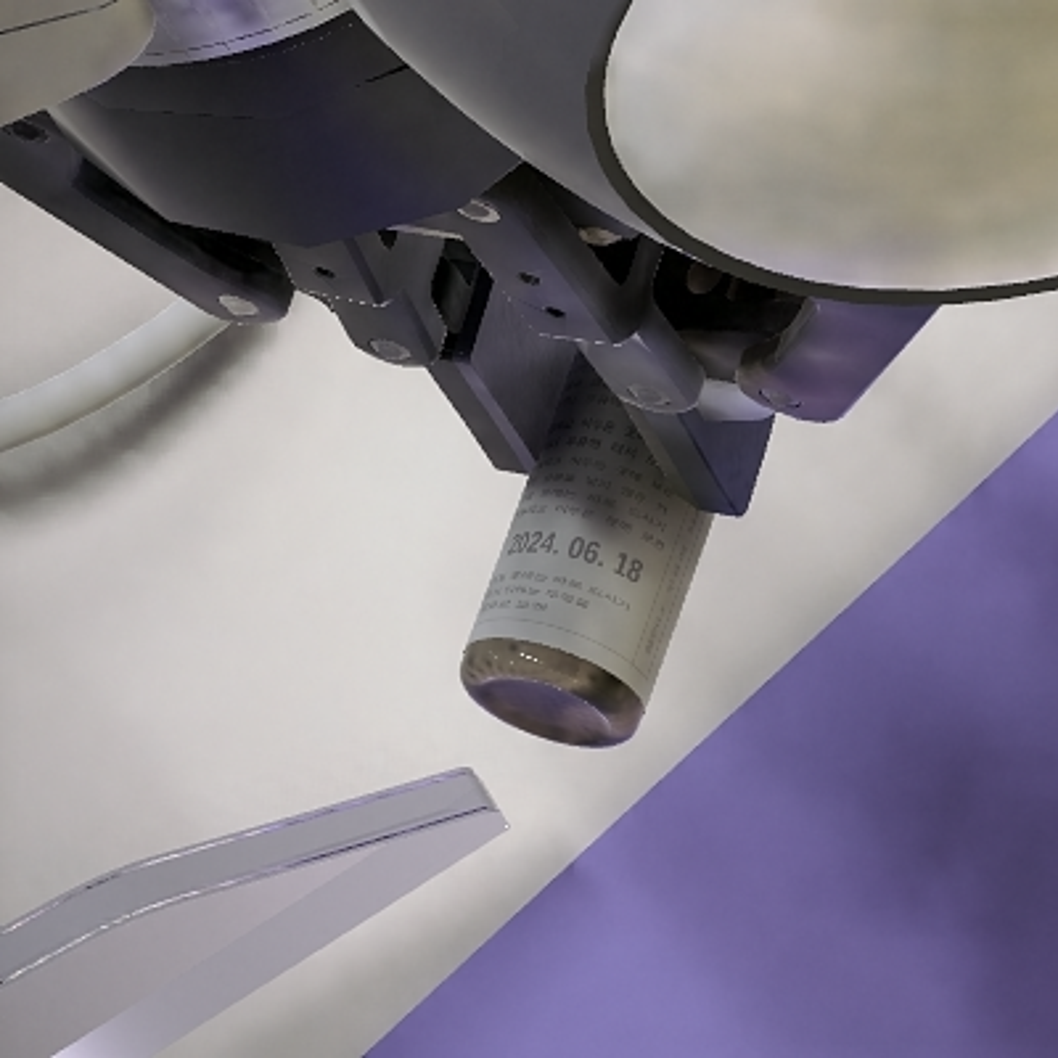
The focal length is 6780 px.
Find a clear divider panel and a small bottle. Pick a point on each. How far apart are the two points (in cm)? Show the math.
Clear divider panel: at (199, 932), depth ≈ 91.6 cm
Small bottle: at (633, 548), depth ≈ 84.4 cm
Gap across the image ≈ 8.0 cm
Depth gap = 91.6 - 84.4 = 7.2 cm
Total distance = √(gap across the image² + depth gap²) = √(8.0² + 7.2²) = 10.8 cm
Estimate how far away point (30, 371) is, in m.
1.006
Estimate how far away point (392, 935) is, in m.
0.961
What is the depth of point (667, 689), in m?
0.971
